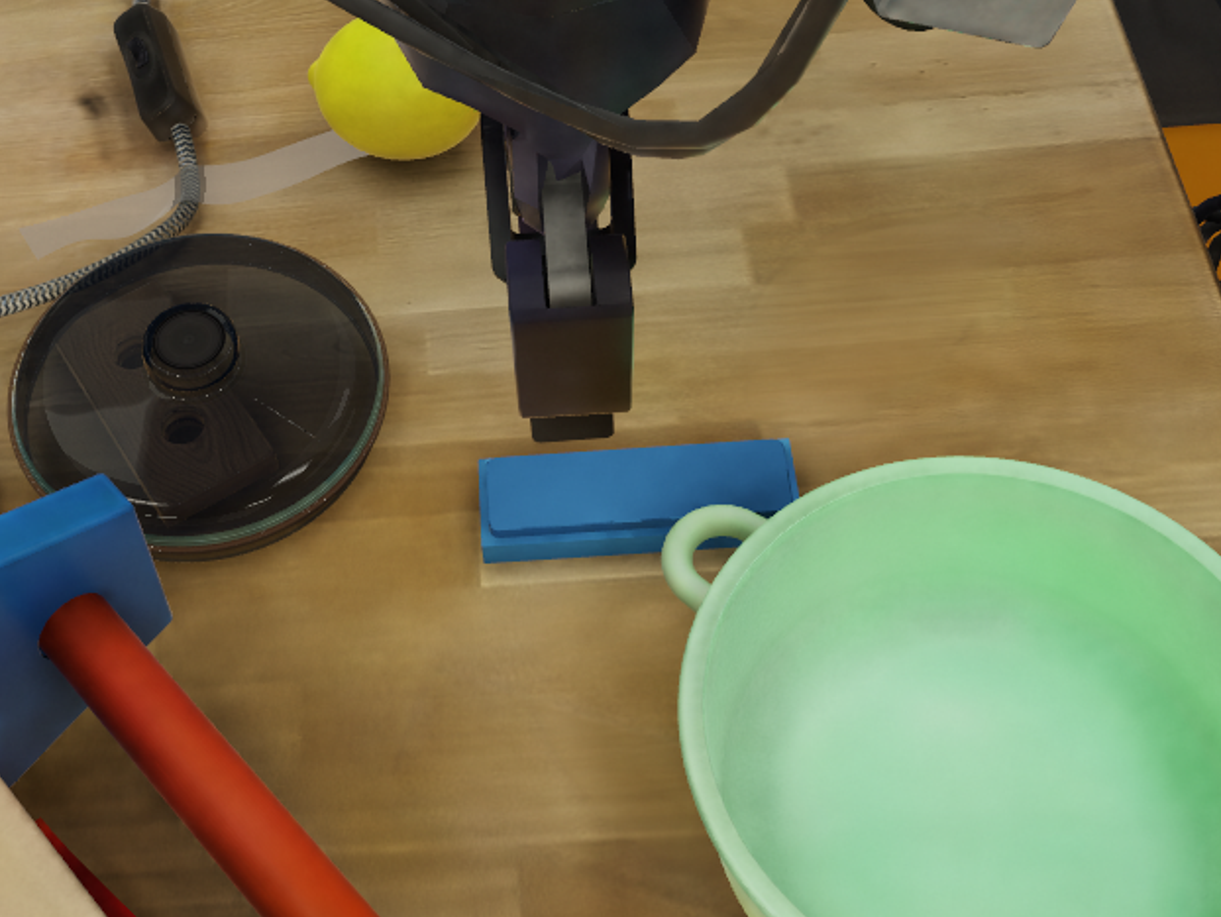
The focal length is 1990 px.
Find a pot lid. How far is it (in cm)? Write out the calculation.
Pixel: (269, 385)
Edge pixels: (49, 306), (356, 475)
Apparent size = sqrt((356 - 49)^2 + (475 - 306)^2) = 350 px
Real size: about 11.7 cm
Depth = focal length * real size / apparent size = 1990 * 11.7 / 350 = 66.5 cm
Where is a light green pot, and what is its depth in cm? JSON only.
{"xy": [864, 660], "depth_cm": 56.2}
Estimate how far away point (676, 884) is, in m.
0.526
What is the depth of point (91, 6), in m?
0.791
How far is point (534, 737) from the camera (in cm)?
55.8
